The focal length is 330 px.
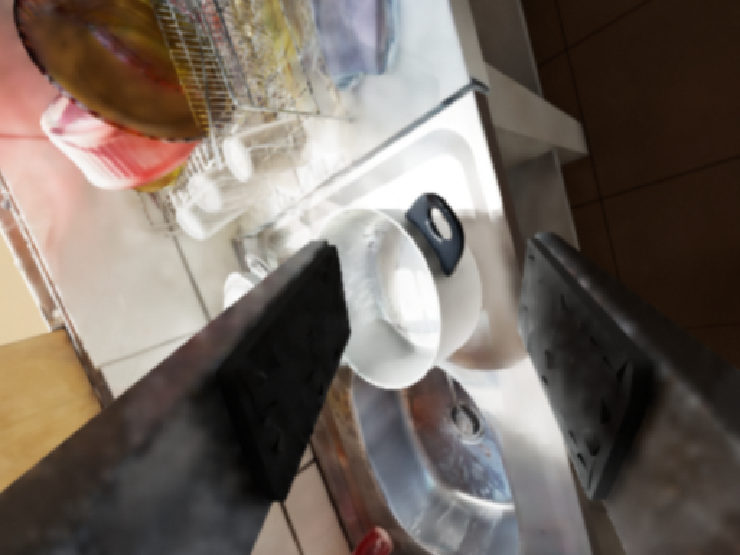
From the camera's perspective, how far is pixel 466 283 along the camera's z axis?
36.2 centimetres

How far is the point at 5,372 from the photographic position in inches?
22.73

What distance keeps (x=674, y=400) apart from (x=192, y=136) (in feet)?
1.940

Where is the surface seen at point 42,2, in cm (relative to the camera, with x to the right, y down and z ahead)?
(-35.1, -30.4, 47.4)

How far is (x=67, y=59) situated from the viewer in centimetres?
48.8

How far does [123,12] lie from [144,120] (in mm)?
144

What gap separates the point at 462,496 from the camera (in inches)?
27.54

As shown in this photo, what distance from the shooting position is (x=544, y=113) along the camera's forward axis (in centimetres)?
69.8

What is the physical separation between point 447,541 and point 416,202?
69.2 cm

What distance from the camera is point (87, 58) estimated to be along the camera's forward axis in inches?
19.81

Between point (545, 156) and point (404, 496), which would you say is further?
point (545, 156)

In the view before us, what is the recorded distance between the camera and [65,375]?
0.610 meters

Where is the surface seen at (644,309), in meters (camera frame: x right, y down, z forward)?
(0.035, 0.004, 0.036)

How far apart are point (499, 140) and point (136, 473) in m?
0.656

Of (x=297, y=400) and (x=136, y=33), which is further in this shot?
(x=136, y=33)

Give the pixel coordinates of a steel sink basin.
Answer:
(455, 516)

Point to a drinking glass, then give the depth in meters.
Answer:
(244, 156), 0.421 meters

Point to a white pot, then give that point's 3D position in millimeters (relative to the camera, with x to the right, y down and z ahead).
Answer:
[414,264], at (78, -15, 482)

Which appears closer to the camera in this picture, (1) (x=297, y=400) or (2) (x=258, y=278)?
(1) (x=297, y=400)

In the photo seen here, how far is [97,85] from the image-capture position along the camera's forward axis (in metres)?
0.501
